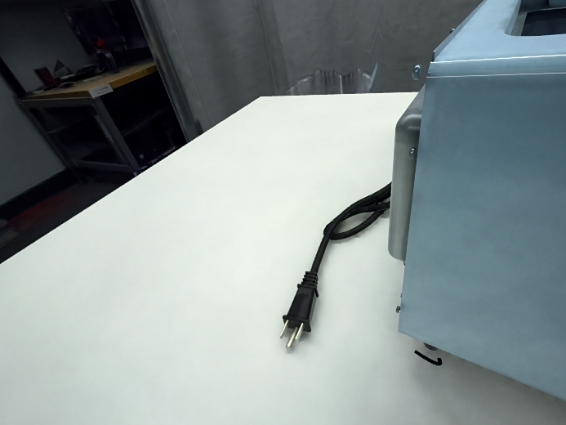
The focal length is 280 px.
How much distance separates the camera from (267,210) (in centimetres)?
40.7

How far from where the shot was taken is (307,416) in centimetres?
20.1

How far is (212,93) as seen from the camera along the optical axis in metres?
1.421

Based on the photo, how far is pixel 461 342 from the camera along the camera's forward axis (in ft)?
0.570

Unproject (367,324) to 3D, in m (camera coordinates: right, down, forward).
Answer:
(0.074, 0.098, 0.245)

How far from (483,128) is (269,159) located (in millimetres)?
448

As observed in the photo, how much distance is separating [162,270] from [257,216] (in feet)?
0.457

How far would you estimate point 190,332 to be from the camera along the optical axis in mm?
275

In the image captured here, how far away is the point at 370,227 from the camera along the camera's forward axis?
339 mm

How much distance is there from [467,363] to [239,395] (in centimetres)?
17.4

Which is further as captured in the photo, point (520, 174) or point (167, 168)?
point (167, 168)

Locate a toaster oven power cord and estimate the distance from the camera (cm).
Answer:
(305,304), 25.2 cm

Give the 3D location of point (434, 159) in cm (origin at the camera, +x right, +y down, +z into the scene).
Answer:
(6.2, -2.2, 11.7)

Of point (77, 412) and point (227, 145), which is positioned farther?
point (227, 145)

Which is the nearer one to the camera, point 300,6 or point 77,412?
point 77,412

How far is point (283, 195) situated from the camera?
42.9 centimetres

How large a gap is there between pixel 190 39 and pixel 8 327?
1.326 m

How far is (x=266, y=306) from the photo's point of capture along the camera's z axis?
0.919 ft
